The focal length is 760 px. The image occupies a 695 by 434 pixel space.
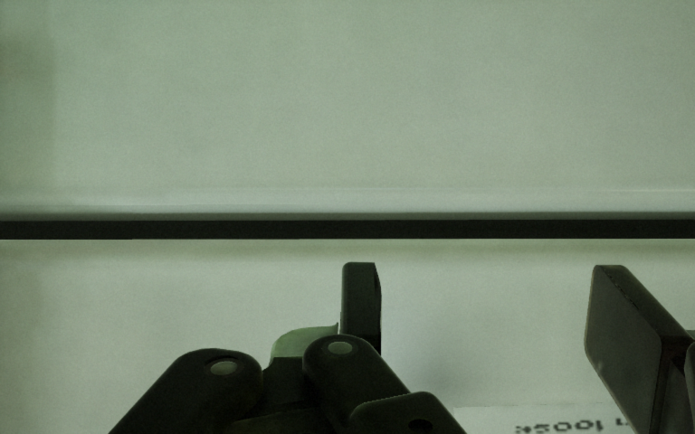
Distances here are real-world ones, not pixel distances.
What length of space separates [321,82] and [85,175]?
0.315 feet

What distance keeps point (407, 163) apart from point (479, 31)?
0.057 metres

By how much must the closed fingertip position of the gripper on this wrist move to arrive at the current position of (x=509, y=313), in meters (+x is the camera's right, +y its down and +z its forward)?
(0.029, 0.017, 0.104)

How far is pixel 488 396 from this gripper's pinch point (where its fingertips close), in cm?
11.4

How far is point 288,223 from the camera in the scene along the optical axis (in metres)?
0.337

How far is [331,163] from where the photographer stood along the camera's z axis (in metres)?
0.282

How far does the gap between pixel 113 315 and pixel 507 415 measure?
0.149m

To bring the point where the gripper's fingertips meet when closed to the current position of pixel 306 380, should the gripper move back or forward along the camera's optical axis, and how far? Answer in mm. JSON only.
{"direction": "back", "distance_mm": 52}

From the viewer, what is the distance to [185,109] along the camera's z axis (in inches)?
11.29

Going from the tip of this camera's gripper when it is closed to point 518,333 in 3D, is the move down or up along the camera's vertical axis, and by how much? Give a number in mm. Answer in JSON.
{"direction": "down", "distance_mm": 24}

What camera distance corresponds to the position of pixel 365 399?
10.7 centimetres

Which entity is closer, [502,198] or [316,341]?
[316,341]

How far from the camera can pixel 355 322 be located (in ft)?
0.443

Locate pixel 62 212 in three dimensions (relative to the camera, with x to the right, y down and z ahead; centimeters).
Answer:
(-11.0, -0.2, 29.4)

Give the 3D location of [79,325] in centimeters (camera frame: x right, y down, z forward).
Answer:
(-10.0, 4.1, 28.2)

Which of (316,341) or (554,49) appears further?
(554,49)

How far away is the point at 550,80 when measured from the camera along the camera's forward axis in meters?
0.281

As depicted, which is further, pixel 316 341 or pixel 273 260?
pixel 273 260

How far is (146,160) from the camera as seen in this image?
28.6 cm

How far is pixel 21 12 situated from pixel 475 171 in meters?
0.185

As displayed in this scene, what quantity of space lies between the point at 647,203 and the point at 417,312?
0.307ft

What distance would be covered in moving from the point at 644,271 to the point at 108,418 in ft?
0.665

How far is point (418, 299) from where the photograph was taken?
0.277 meters

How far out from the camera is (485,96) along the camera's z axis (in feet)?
0.924

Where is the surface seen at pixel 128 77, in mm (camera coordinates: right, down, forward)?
(-83, -53, 289)
